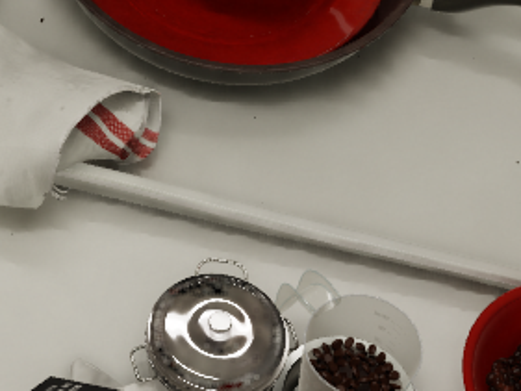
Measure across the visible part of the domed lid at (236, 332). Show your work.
Real size ~ 9.6 cm
Edges: (148, 332), (285, 332)
Size in pixels = 285 - 148 = 137 px
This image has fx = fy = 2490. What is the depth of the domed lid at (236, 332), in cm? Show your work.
Distance = focal length * real size / size in pixels = 2490 * 9.6 / 137 = 174.5 cm
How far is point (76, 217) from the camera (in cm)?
182.5
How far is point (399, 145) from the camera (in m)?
1.908
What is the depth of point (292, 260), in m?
1.832
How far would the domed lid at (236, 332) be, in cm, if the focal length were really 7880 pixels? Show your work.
Distance = focal length * real size / size in pixels = 7880 * 9.6 / 137 = 552.2 cm
